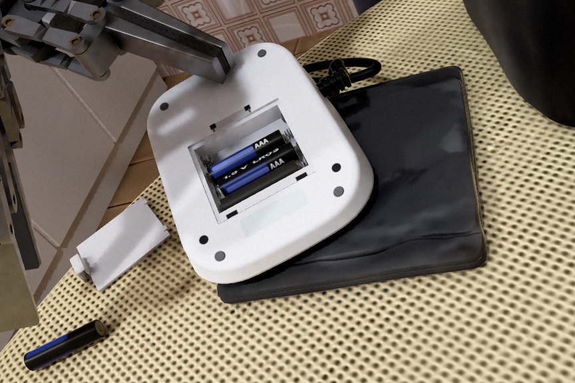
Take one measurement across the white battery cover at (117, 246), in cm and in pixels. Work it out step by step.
Physical size: about 5.7 cm
Opposite edges: (78, 277), (156, 216)
Size in the image = sqrt((156 - 78)^2 + (277 - 216)^2) = 99 px
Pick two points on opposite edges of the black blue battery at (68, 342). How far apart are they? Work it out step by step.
Physical size: about 4.5 cm
Opposite edges: (25, 364), (103, 326)
Size in the image = sqrt((103 - 25)^2 + (364 - 326)^2) = 87 px
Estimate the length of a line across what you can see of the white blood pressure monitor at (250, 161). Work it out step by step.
Physical size: about 10.0 cm
Opposite edges: (164, 189), (349, 130)
Size in the image = sqrt((349 - 164)^2 + (189 - 130)^2) = 194 px
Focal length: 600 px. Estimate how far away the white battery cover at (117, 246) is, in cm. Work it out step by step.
Distance from the camera = focal length * physical size / size in the image = 600 * 5.7 / 99 = 34.5 cm
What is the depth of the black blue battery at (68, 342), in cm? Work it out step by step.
Distance from the camera = focal length * physical size / size in the image = 600 * 4.5 / 87 = 31.0 cm
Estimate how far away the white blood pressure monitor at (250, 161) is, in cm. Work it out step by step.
Distance from the camera = focal length * physical size / size in the image = 600 * 10.0 / 194 = 30.9 cm
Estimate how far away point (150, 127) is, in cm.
33.3
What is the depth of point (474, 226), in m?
0.27
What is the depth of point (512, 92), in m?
0.34
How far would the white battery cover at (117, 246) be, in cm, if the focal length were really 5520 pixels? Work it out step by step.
Distance from the camera = focal length * physical size / size in the image = 5520 * 5.7 / 99 = 317.8 cm
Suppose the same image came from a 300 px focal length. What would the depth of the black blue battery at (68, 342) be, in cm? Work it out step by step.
Distance from the camera = focal length * physical size / size in the image = 300 * 4.5 / 87 = 15.5 cm
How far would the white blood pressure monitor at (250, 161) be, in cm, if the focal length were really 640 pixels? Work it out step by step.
Distance from the camera = focal length * physical size / size in the image = 640 * 10.0 / 194 = 33.0 cm
